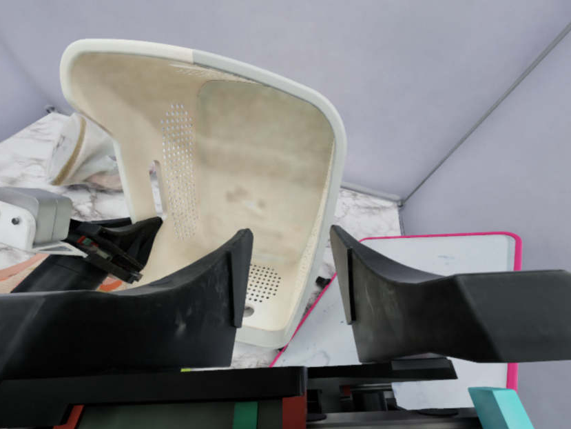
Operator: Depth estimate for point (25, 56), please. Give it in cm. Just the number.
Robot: 61.5
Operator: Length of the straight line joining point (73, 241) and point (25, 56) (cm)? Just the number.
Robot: 74.4
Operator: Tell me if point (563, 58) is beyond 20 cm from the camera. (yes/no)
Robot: Yes.
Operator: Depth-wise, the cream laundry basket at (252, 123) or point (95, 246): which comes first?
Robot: point (95, 246)
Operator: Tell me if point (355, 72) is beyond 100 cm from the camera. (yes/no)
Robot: No.
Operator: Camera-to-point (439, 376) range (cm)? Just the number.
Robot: 6.3
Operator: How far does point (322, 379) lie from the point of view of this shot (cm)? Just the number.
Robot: 6.6
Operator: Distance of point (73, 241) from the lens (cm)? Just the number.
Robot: 23.3
